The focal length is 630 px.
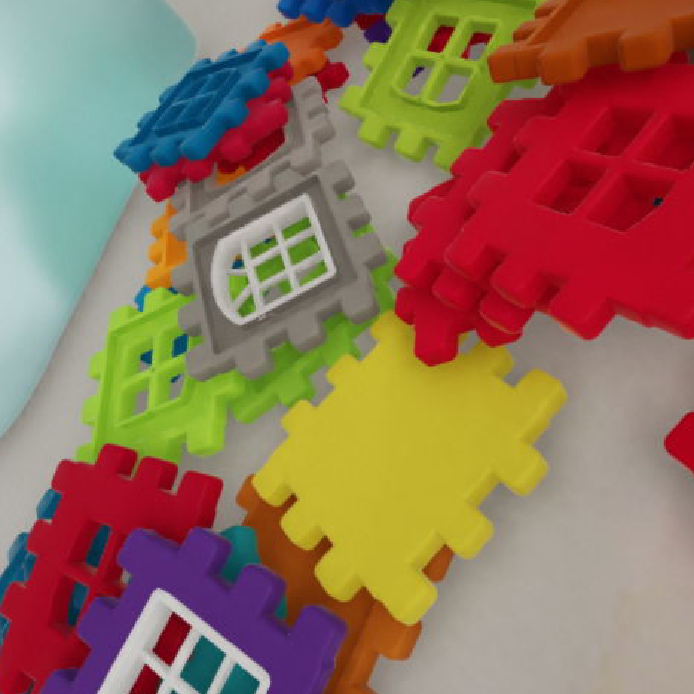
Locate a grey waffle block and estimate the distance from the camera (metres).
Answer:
[256,225], 0.170 metres

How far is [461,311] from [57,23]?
0.216 meters

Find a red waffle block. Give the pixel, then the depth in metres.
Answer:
(654,287), 0.082 metres

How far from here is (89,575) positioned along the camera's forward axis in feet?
0.467

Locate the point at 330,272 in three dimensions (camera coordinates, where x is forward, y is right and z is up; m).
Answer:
(0.151, -0.003, 0.018)

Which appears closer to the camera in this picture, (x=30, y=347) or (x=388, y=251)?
(x=388, y=251)

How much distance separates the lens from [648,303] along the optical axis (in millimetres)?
81

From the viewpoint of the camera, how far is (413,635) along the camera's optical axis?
0.111 metres

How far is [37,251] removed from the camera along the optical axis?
0.790ft

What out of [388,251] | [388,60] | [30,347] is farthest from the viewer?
[30,347]

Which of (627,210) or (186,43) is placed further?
(186,43)

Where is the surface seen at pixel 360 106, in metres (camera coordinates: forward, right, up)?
(0.181, 0.004, 0.069)

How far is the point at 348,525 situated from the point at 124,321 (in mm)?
107

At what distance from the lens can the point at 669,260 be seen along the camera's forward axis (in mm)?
82

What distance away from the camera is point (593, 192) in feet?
0.323

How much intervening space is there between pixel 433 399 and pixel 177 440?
2.81 inches

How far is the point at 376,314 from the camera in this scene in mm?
146

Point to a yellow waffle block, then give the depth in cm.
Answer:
(355, 473), 12.4 cm

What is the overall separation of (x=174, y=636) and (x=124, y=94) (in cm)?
22.2

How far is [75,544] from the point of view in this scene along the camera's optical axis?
15.0cm
